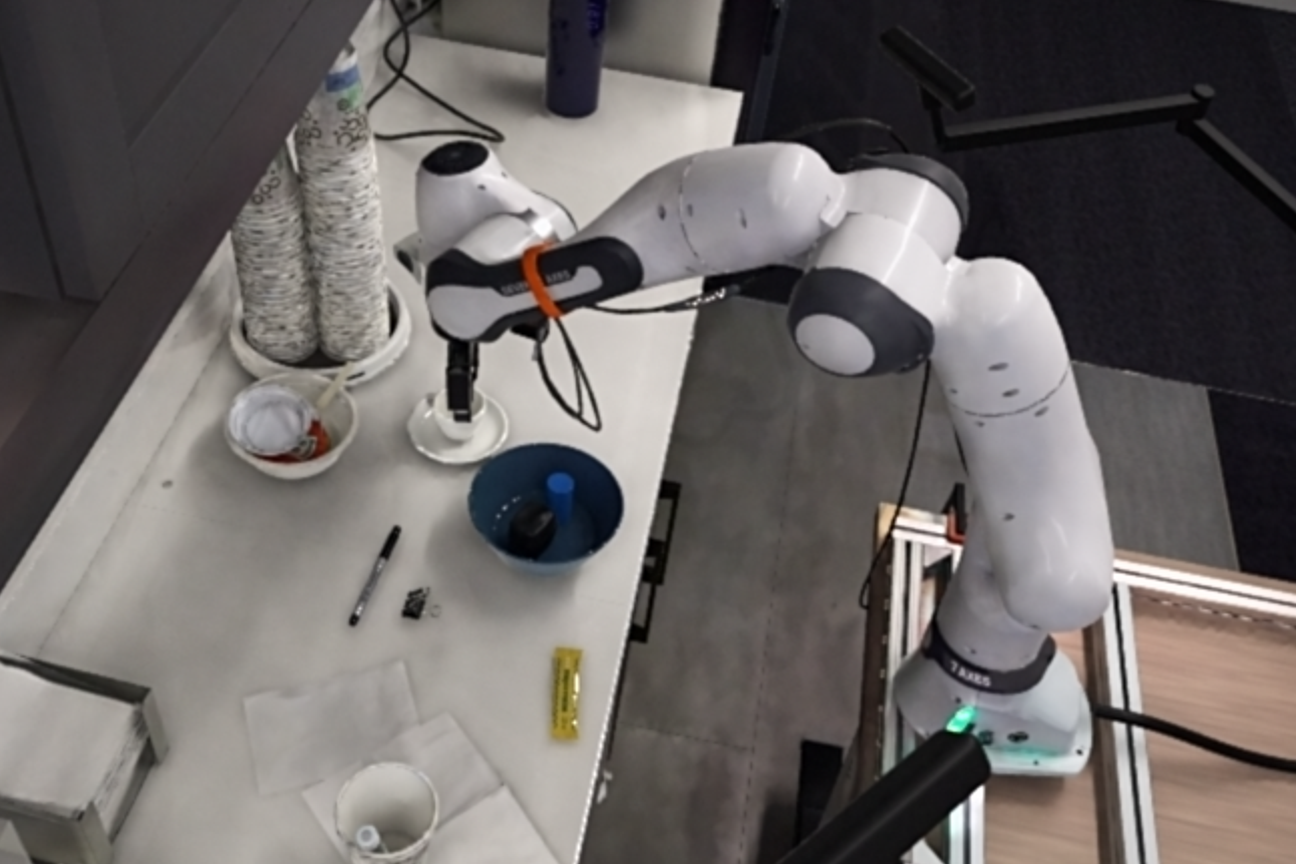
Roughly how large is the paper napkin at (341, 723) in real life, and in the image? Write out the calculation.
Physical size ~ 16.6 cm
Opposite edges: (250, 746), (414, 705)
Apparent size = sqrt((414 - 250)**2 + (746 - 705)**2) = 169 px
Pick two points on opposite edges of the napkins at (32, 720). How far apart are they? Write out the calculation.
Physical size ~ 12.4 cm
Opposite edges: (3, 795), (53, 669)
Apparent size = sqrt((53 - 3)**2 + (795 - 669)**2) = 136 px
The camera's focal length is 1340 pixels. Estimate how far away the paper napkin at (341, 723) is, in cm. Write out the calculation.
Depth = focal length * physical size / apparent size = 1340 * 16.6 / 169 = 131.6 cm
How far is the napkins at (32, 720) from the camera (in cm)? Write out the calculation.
Depth = focal length * physical size / apparent size = 1340 * 12.4 / 136 = 122.2 cm
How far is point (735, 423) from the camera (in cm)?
288.7
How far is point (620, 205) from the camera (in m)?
1.195
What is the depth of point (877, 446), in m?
2.878
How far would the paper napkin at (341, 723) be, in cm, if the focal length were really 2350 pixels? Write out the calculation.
Depth = focal length * physical size / apparent size = 2350 * 16.6 / 169 = 230.8 cm
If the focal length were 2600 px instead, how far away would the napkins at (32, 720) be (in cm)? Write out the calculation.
Depth = focal length * physical size / apparent size = 2600 * 12.4 / 136 = 237.1 cm
